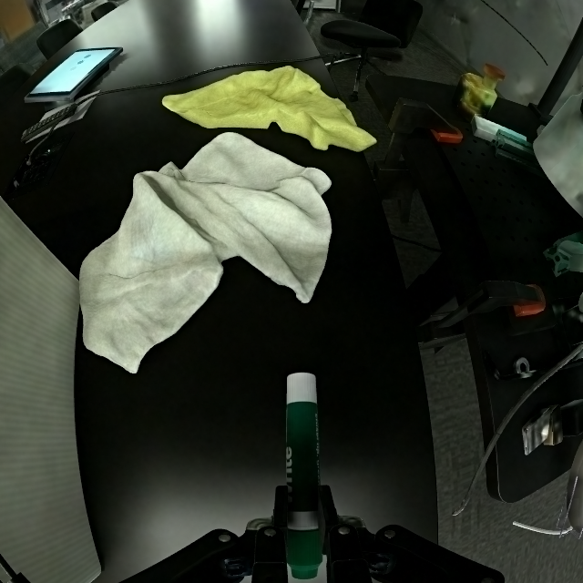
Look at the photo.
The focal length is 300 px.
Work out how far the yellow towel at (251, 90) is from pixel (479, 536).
1547 millimeters
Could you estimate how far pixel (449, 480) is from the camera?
808 millimeters
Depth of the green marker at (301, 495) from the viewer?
129 millimeters
